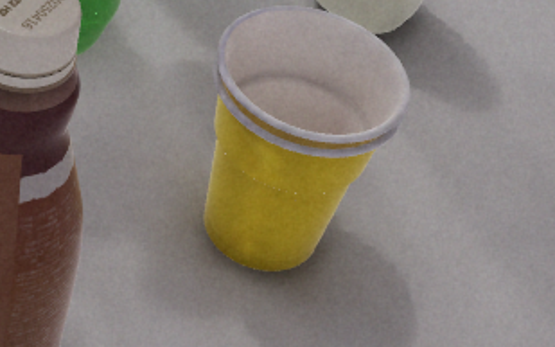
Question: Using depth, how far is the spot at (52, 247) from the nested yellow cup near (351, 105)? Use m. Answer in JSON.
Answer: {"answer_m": 0.165}

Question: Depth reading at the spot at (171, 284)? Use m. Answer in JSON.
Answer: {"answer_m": 0.559}

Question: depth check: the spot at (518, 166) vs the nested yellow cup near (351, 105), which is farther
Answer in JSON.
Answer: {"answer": "spot at (518, 166)"}

